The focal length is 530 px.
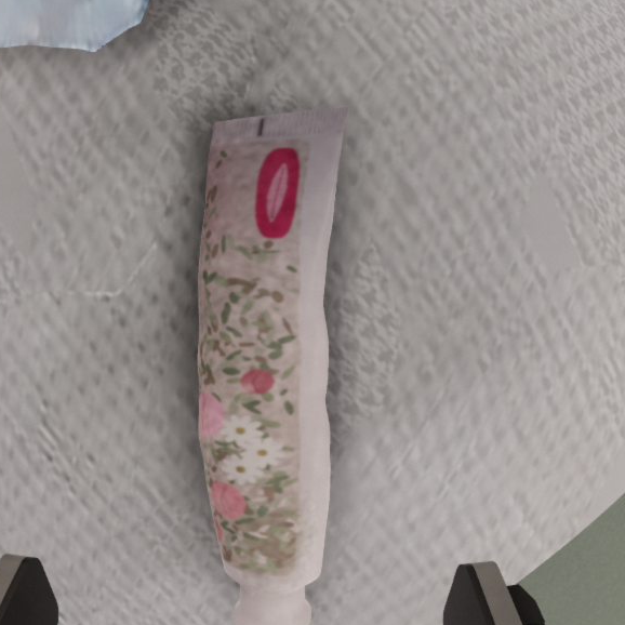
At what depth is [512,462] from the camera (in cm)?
20.2

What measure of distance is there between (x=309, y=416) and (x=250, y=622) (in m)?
0.08

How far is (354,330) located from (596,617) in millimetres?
1278

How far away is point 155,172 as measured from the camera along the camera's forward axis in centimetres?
17.9

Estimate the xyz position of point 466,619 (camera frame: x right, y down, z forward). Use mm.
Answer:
(30, 58, 87)

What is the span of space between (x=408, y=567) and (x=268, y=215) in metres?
0.15

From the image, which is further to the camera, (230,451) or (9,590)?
(230,451)

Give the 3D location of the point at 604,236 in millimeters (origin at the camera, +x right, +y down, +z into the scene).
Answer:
(119, -32, 193)

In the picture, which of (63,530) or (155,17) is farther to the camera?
(63,530)

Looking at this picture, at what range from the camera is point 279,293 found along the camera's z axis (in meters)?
0.17

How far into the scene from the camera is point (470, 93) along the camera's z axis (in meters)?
0.18

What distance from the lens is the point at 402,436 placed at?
19.7cm

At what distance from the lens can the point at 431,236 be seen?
0.19 metres

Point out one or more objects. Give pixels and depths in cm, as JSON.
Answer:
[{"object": "white tube", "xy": [289, 453], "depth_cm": 17.0}]

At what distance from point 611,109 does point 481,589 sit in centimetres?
19.4

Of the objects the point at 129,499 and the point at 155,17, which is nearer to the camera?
the point at 155,17

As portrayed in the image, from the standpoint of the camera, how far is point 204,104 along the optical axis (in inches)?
6.98

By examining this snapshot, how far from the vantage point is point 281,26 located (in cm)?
17.5
